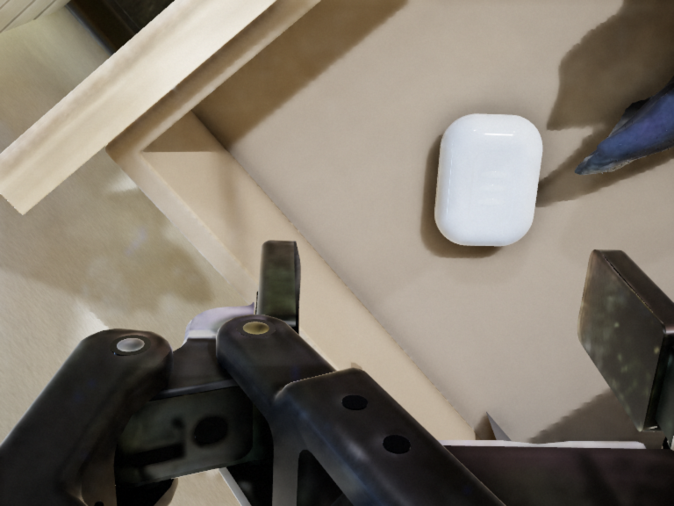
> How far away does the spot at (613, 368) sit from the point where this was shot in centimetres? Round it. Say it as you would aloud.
Sixteen centimetres.
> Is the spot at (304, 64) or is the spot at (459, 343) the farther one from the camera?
The spot at (459, 343).
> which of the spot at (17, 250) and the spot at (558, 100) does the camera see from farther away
The spot at (17, 250).
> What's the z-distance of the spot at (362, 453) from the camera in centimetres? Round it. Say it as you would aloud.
Nine centimetres.
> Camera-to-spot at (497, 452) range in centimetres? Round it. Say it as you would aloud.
Ten centimetres.
